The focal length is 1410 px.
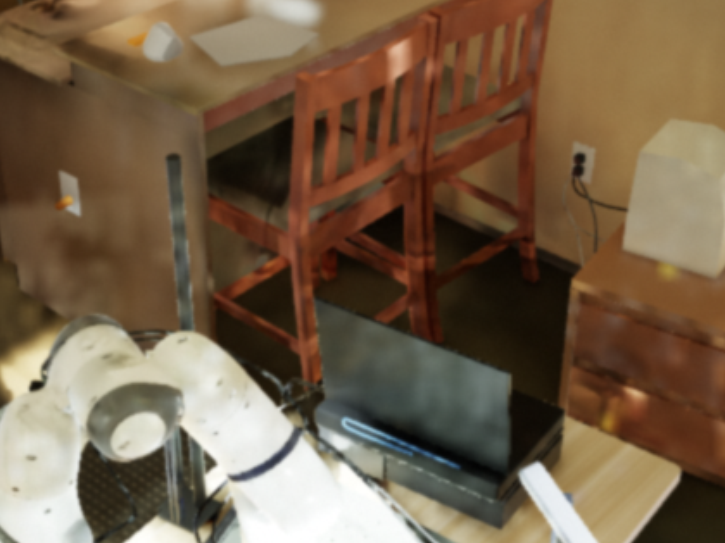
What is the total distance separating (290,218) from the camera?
3417 mm

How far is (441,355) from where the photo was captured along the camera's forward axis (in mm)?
2255

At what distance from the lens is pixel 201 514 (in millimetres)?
2421

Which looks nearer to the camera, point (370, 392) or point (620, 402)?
point (370, 392)

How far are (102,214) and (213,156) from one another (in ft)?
1.098

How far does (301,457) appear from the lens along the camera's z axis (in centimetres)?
189.4

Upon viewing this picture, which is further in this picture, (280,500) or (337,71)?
(337,71)

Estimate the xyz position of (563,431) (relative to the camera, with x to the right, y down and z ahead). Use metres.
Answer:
(0.373, 0.298, 2.613)

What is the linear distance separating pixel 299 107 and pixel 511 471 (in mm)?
1184

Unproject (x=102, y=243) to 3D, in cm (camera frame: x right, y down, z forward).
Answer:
(-70.3, -7.5, 379.9)

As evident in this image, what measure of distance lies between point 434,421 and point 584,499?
320mm

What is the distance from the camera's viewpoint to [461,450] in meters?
2.374

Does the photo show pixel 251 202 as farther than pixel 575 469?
Yes

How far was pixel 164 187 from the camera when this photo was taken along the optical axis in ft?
11.446

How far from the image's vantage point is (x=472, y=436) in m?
2.336

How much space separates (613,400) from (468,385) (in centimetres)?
141.6

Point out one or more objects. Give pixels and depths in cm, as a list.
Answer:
- wooden chair [266, 185]: 358.9 cm
- laptop computer [441, 404]: 233.0 cm
- dark rectangular box [423, 481]: 243.5 cm

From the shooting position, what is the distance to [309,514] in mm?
1882
